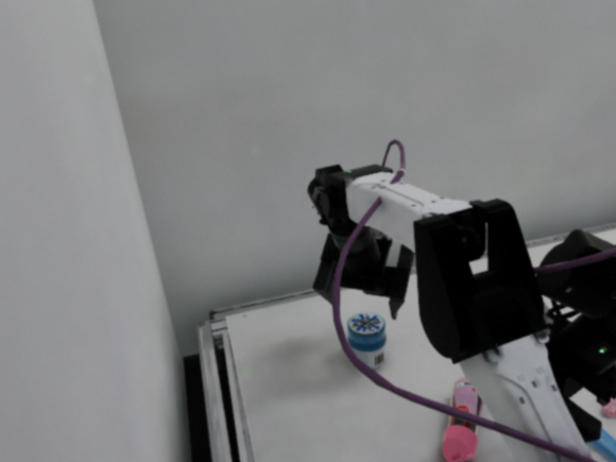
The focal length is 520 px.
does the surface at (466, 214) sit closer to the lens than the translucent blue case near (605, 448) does yes
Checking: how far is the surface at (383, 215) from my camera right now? approximately 0.569 m
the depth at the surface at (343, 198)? approximately 0.639 m
